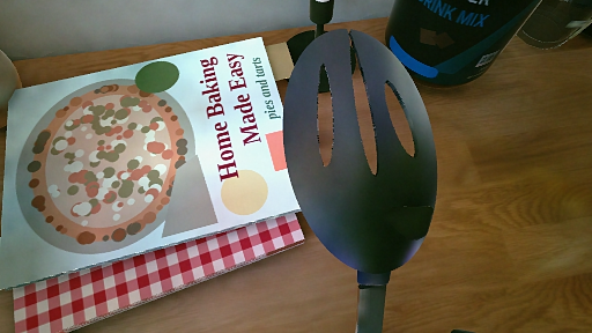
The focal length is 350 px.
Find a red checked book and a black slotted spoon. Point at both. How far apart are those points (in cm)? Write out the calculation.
Red checked book: at (126, 282), depth ≈ 30.6 cm
Black slotted spoon: at (374, 211), depth ≈ 13.2 cm
Difference across the image ≈ 19.9 cm
Depth difference = 30.6 - 13.2 = 17.4 cm
Total distance = sqrt(difference across the image^2 + depth difference^2) = sqrt(19.9^2 + 17.4^2) = 26.4 cm
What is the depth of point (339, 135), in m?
0.135
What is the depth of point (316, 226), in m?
0.134
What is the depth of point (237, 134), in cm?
35.0
